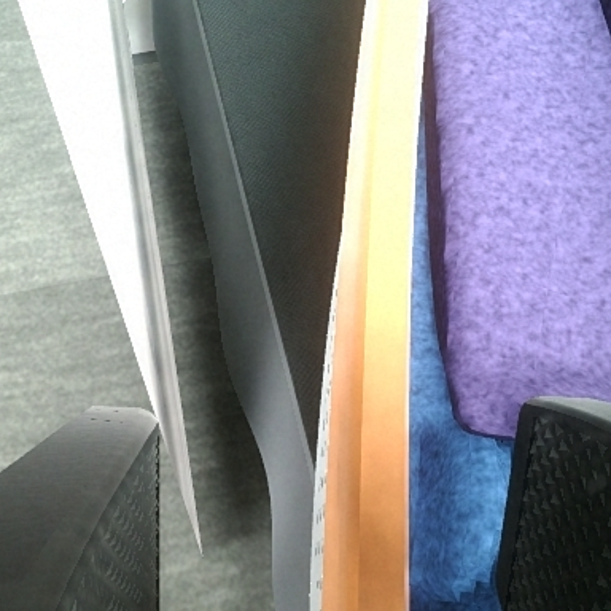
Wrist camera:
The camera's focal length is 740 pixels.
EE vertical move in image to aim at the spot at pixel (196, 131):
up
claw tip to the spot at pixel (323, 123) distance:
11.6 in
side shift to align with the spot at pixel (511, 56):
3.7 in right
sideways move to the spot at pixel (196, 131):
0.7 in left
